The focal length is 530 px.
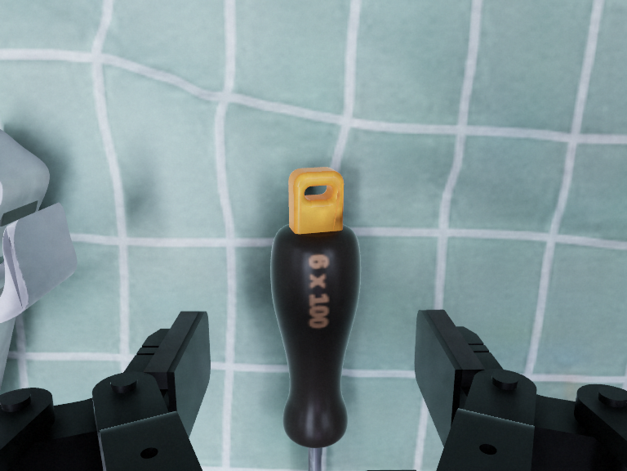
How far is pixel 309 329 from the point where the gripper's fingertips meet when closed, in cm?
2.0

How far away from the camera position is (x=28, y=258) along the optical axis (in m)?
0.134

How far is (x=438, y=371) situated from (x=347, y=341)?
5.7cm

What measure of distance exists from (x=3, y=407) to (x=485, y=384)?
0.298 ft

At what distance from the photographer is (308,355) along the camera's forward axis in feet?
0.572

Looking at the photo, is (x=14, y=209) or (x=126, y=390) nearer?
(x=126, y=390)

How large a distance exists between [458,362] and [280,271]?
0.223 ft

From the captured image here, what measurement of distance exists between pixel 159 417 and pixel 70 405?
0.106 feet

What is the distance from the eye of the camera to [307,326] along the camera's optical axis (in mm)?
168

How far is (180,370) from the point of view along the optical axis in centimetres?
11.7

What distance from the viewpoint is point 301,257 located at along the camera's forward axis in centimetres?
16.1

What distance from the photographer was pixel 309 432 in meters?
0.184

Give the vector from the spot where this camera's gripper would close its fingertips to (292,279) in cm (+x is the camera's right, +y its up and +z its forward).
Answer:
(-0.6, 1.7, 1.5)

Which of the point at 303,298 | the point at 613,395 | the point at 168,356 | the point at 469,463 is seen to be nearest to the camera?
the point at 469,463

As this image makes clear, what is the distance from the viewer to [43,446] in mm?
96

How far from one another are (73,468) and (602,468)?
9.9 centimetres

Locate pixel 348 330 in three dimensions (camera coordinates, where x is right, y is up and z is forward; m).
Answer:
(0.012, -0.032, 0.176)

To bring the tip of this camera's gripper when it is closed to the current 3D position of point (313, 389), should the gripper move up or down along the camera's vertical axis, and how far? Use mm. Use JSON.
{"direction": "down", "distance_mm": 22}

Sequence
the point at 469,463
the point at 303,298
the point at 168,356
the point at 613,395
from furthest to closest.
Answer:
the point at 303,298
the point at 168,356
the point at 613,395
the point at 469,463

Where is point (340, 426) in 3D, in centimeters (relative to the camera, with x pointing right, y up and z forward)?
(1.0, -6.8, 18.7)

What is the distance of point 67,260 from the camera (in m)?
0.153

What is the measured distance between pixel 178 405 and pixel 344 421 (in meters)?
0.090

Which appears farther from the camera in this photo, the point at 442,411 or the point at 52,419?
the point at 442,411

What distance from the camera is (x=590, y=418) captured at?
9.7 centimetres

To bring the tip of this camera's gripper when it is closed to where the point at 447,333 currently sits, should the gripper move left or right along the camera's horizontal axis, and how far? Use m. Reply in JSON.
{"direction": "right", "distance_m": 0.034}

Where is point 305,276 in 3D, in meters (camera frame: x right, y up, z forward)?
(-0.002, -0.013, 0.162)

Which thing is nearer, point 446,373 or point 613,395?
point 613,395
